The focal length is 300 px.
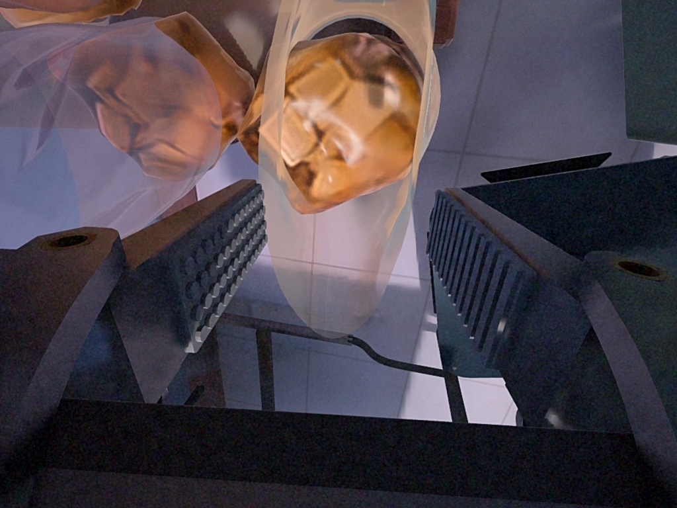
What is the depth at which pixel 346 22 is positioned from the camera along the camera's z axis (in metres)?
0.251

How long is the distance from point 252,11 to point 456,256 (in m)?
0.299

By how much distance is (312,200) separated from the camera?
21.8cm

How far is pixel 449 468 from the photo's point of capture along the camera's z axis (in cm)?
2.1

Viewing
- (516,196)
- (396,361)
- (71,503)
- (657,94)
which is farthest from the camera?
(396,361)

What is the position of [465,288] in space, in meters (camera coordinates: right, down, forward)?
(0.029, 0.008, 0.070)

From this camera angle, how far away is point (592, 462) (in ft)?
0.070

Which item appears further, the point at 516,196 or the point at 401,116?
the point at 516,196

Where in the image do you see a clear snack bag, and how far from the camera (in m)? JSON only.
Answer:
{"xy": [331, 156], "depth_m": 0.202}

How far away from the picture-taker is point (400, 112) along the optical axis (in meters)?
0.192

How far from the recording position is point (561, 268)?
0.158ft

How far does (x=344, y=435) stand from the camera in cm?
2.2

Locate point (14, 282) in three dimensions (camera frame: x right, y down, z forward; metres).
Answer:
(-0.034, 0.003, 0.031)

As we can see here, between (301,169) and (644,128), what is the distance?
17.9 centimetres

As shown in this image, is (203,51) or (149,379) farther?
(203,51)

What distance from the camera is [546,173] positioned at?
68.5 centimetres

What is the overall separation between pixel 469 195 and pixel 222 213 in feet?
0.224
